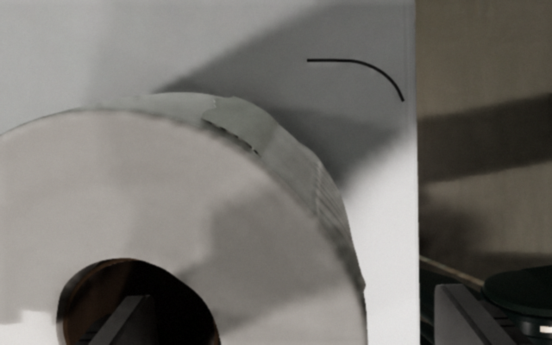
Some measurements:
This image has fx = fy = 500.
What depth would a depth sensor at the camera report for the spot at pixel <276, 156>?
[A] 9.9 cm [B] 15.2 cm

B

Camera distance of the spot at pixel <73, 299>?
[A] 6.8 cm [B] 14.7 cm [C] 21.5 cm [D] 10.0 cm

B

What is the depth value of the spot at pixel <236, 194>?
[A] 20.1 cm [B] 6.1 cm [C] 9.1 cm [D] 13.6 cm

D

Depth of the spot at pixel <244, 342> from the viewer?
[A] 44.5 cm [B] 25.2 cm [C] 14.3 cm [D] 78.5 cm

C

What distance is the spot at pixel <80, 272> from the camera at?
[A] 7.8 cm [B] 14.6 cm [C] 4.1 cm

B

